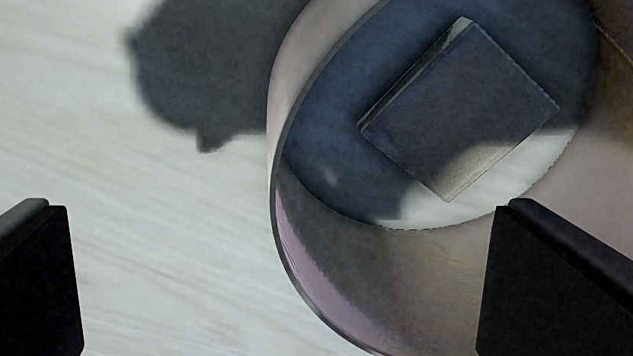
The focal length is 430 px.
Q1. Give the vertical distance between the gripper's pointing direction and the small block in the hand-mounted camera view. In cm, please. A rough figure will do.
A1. up: 2

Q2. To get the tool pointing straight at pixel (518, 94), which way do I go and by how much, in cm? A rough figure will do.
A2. right: 8, up: 2

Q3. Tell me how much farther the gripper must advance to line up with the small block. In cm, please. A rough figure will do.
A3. 7

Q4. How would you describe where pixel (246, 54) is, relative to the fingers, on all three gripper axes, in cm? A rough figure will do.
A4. left: 1, up: 3, forward: 8

